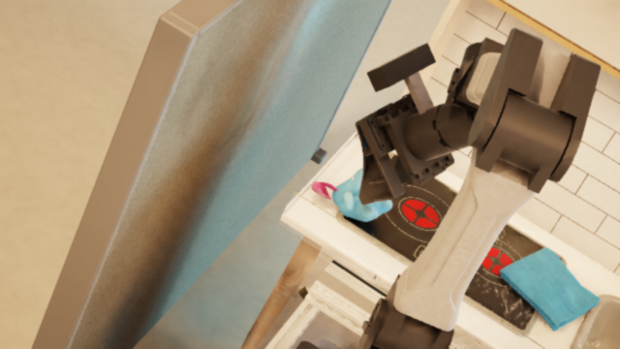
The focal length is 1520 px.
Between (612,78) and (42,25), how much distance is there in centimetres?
133.8

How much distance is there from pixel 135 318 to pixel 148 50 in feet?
2.20

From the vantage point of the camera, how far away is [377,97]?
10.340 ft

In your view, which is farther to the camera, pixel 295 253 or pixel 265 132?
pixel 265 132

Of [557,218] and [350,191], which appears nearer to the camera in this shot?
[350,191]

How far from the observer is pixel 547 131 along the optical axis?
1.40 metres

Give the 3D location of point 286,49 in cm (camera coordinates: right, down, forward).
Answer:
(-3.3, -17.4, 212.5)

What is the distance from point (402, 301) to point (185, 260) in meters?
0.86

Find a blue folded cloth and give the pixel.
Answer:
(539,279)

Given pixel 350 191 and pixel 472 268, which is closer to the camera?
pixel 472 268

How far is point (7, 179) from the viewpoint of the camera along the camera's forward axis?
2542 mm

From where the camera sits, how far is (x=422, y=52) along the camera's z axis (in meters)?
1.78

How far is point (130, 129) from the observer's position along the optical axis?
1727 millimetres

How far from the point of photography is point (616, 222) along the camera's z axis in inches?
79.13

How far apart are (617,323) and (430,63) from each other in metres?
0.47

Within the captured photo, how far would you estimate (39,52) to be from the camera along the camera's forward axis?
2836 millimetres

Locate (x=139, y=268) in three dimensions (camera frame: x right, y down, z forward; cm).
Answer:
(-23.1, 12.7, 206.8)

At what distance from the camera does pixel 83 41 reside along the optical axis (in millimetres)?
2916
